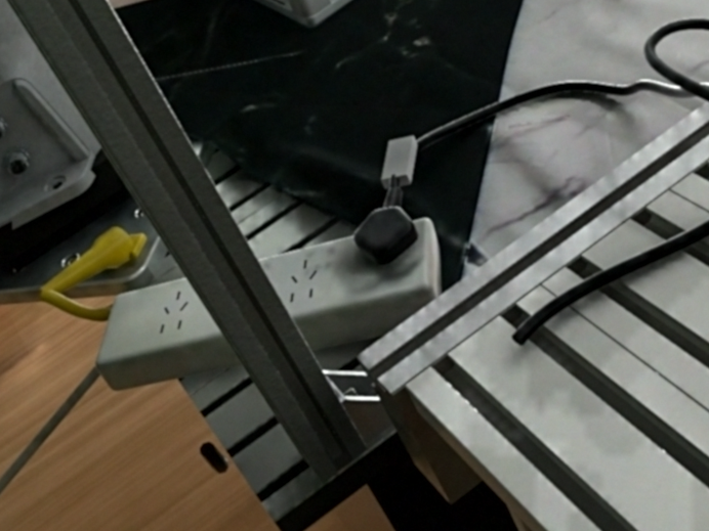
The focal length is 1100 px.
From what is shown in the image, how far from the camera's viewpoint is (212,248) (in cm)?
48.6

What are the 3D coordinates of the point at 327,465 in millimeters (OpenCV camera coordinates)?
(-14, 102, 570)

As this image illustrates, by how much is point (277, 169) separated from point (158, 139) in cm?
34.9

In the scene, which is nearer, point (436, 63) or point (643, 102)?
point (643, 102)

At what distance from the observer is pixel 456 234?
26.40 inches

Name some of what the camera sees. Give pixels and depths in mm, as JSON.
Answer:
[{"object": "plug", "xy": [391, 220], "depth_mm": 633}, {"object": "black cable", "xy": [629, 267], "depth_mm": 499}]

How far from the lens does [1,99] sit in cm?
72.9

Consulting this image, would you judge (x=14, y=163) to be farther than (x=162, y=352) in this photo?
Yes

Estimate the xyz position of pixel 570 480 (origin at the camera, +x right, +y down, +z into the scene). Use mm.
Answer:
(87, 87, 450)

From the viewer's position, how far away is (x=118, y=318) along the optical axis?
685 millimetres

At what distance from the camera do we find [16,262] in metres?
0.79

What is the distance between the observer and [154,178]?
1.465 feet

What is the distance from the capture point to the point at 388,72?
0.83 metres

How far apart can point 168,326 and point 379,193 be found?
0.16 meters

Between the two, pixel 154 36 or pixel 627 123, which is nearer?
pixel 627 123

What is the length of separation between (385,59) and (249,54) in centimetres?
14.3

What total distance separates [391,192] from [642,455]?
0.885ft

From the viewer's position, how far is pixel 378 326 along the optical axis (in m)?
0.62
